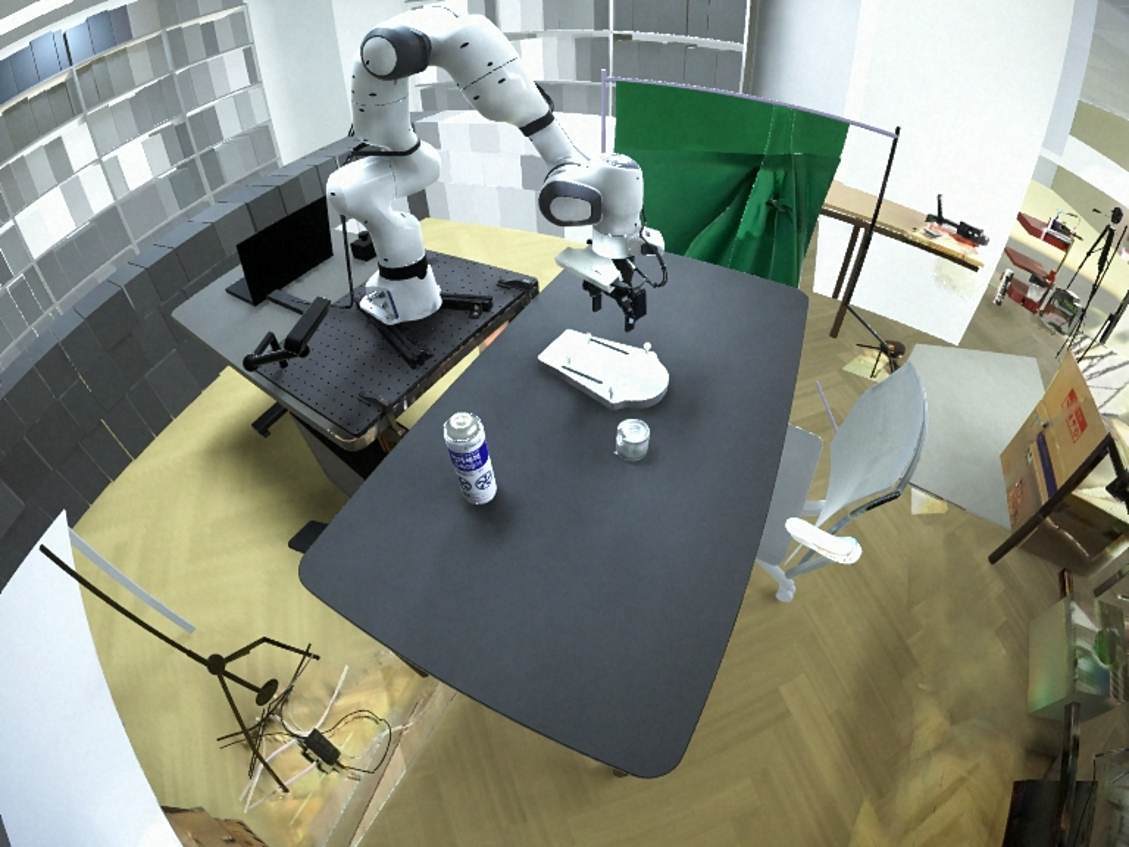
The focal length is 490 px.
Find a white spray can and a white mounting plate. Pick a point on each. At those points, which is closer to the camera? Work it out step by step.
White spray can: pixel (463, 433), depth ~ 70.6 cm
White mounting plate: pixel (594, 358), depth ~ 104.9 cm
Compare the depths: 70.6 < 104.9
Answer: white spray can
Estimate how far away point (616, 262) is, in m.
0.85
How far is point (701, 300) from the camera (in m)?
1.24
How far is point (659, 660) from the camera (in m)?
0.64
